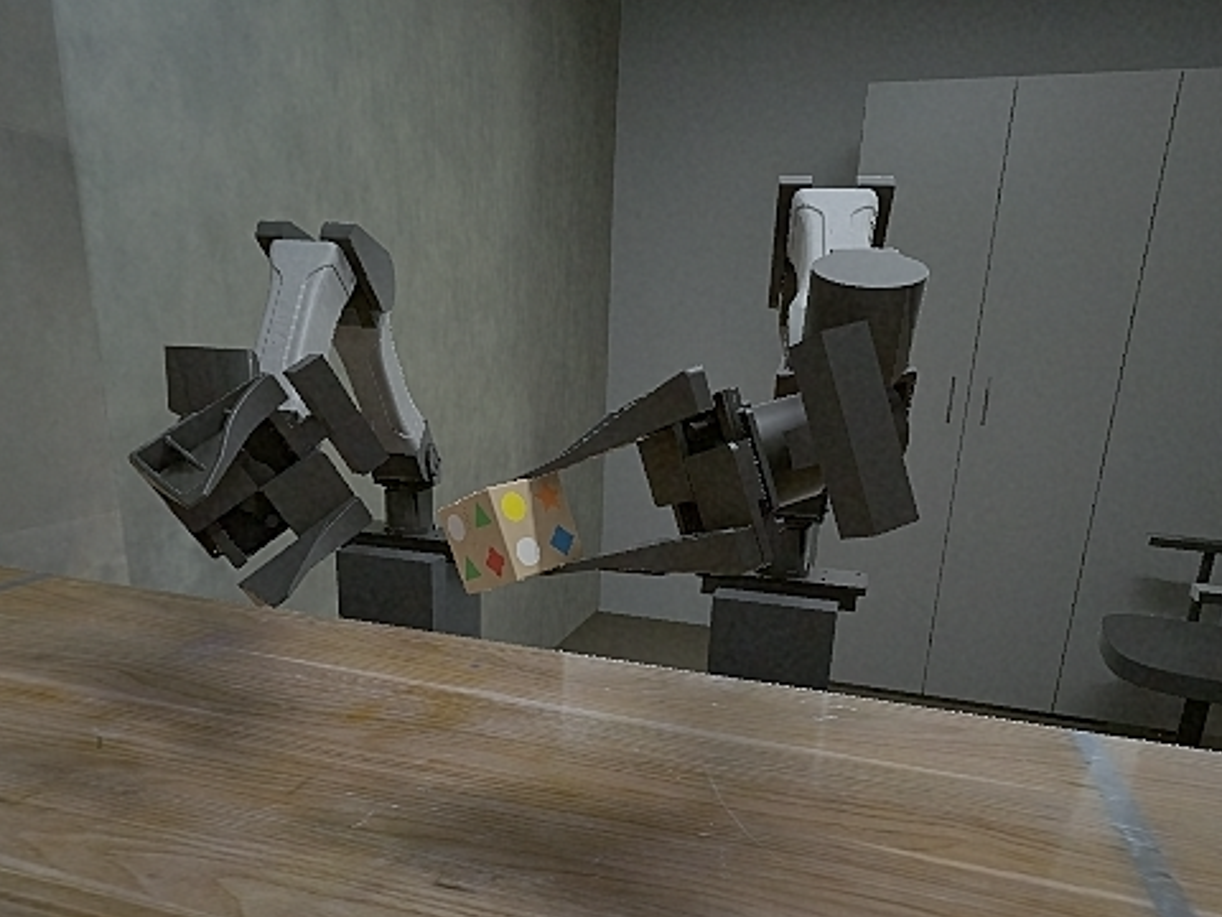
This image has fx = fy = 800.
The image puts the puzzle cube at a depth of 41.9cm.
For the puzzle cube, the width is 6.7cm.
